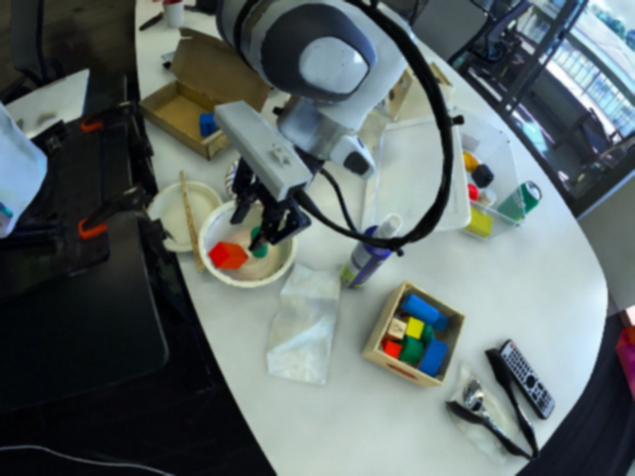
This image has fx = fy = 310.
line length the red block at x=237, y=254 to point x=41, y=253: 0.30 metres.
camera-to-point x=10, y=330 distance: 0.25 metres.
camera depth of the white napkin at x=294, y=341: 0.45 metres.
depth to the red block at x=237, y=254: 0.47 metres.
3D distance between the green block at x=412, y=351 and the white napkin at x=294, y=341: 0.18 metres.
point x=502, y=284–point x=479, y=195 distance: 0.21 metres.
